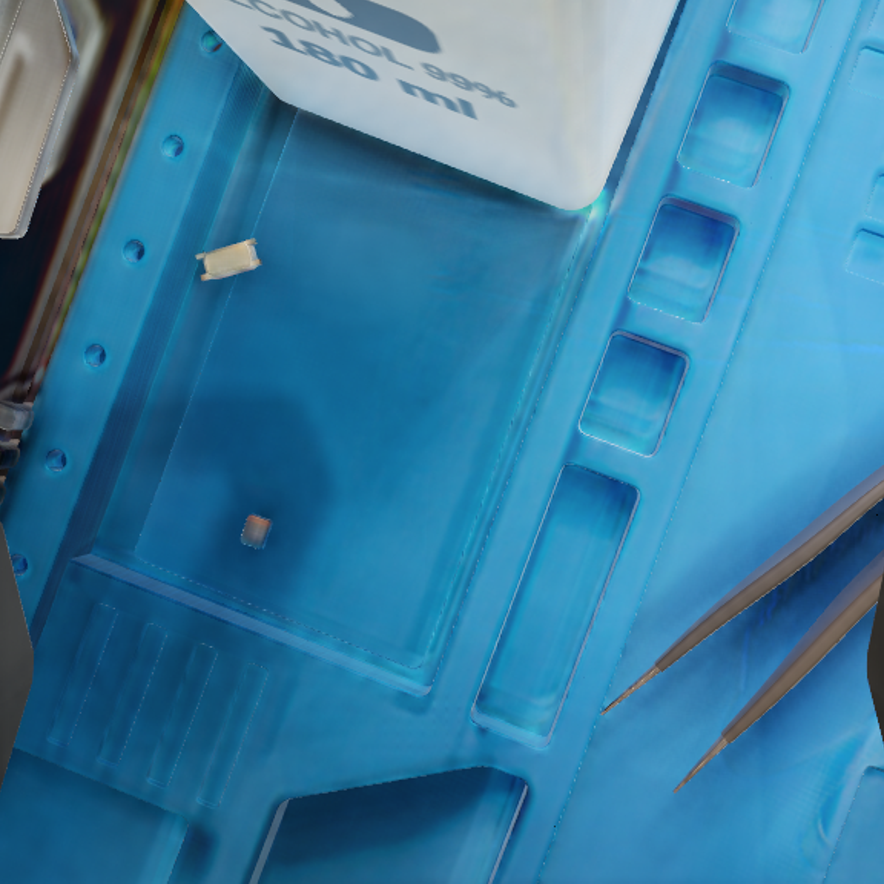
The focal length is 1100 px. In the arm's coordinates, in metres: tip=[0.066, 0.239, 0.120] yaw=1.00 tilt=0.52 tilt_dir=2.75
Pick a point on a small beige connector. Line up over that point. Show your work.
Small beige connector: at (238, 252)
Spot straight below the gripper: (518, 515)
Offset right in the picture ≈ -0.039 m
Offset up in the picture ≈ 0.037 m
Picture right, in the arm's axes = (cos(yaw), sin(yaw)) = (cos(1.00), sin(1.00)) = (0.540, 0.841)
Picture up, in the arm's axes = (-sin(yaw), cos(yaw)) = (-0.841, 0.540)
Move = offset right · picture right + offset up · picture up = -0.039 · (0.540, 0.841) + 0.037 · (-0.841, 0.540) = (-0.052, -0.013) m
Target = tip + move = (0.066, 0.239) + (-0.052, -0.013) = (0.014, 0.226) m
Length of the move = √((-0.052)² + (-0.013)²) = 0.054 m
Lined up before the move (within 0.02 m)? 0.054 ≥ 0.02, so no
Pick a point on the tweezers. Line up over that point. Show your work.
Tweezers: at (858, 505)
Spot straight below the gripper: (518, 515)
Offset right in the picture ≈ 0.043 m
Offset up in the picture ≈ 0.003 m
Picture right, in the arm's axes = (cos(yaw), sin(yaw)) = (cos(1.00), sin(1.00)) = (0.540, 0.841)
Picture up, in the arm's axes = (-sin(yaw), cos(yaw)) = (-0.841, 0.540)
Move = offset right · picture right + offset up · picture up = 0.043 · (0.540, 0.841) + 0.003 · (-0.841, 0.540) = (0.021, 0.038) m
Target = tip + move = (0.066, 0.239) + (0.021, 0.038) = (0.087, 0.277) m
Length of the move = √(0.021² + 0.038²) = 0.043 m
Lined up before the move (within 0.02 m)? 0.043 ≥ 0.02, so no
